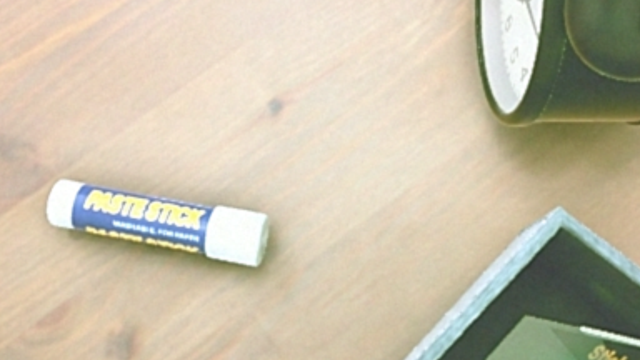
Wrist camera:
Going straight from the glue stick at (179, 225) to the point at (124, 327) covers 5.0cm.
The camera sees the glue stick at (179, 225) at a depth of 32.2cm.
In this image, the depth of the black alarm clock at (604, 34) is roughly 23.0cm.
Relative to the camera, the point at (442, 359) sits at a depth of 32.0cm.
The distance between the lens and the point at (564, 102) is 27.0cm.
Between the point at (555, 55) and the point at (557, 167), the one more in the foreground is the point at (555, 55).
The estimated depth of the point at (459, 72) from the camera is 34.3cm.
